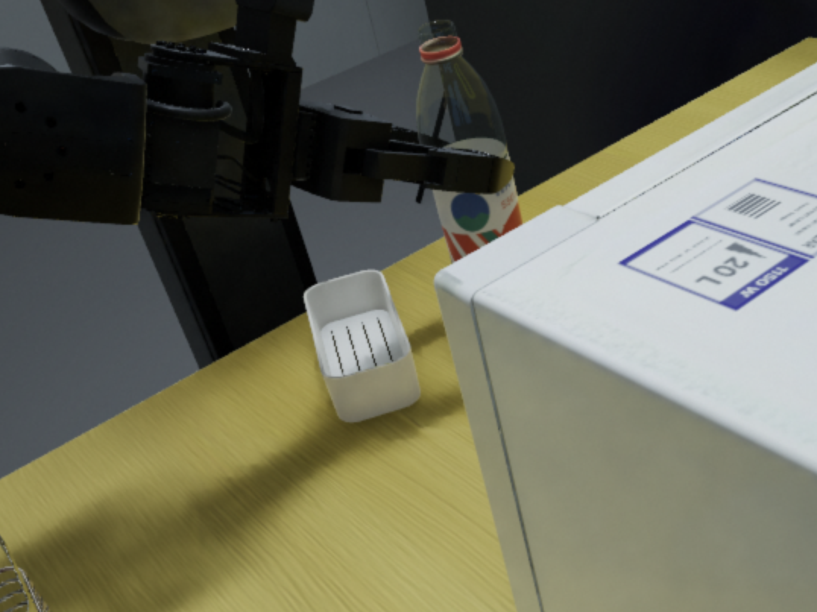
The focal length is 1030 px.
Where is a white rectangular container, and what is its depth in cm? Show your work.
Location: (363, 391)
Opposite edges: (317, 358), (405, 332)
Size in the image = √((405 - 317)² + (358 - 332)²) = 92 px
Real size ≈ 7.3 cm
Depth = focal length × real size / size in the image = 1030 × 7.3 / 92 = 81.7 cm
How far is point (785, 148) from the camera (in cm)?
50.0
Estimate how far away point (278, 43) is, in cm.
63.1
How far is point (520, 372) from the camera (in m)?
0.44
